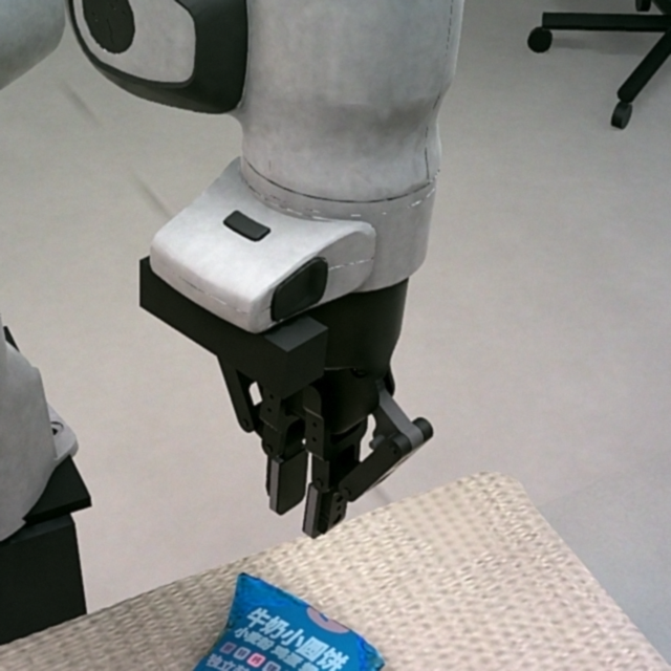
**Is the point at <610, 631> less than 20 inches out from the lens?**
no

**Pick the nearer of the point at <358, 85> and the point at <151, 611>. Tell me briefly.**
the point at <358, 85>

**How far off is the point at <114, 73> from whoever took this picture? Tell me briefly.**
Maybe 21.9 inches.

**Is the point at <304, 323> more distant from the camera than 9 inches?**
yes

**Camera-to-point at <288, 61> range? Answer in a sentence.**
I'd say 20.3 inches.

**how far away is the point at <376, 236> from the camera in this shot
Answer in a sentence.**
That's 21.9 inches.

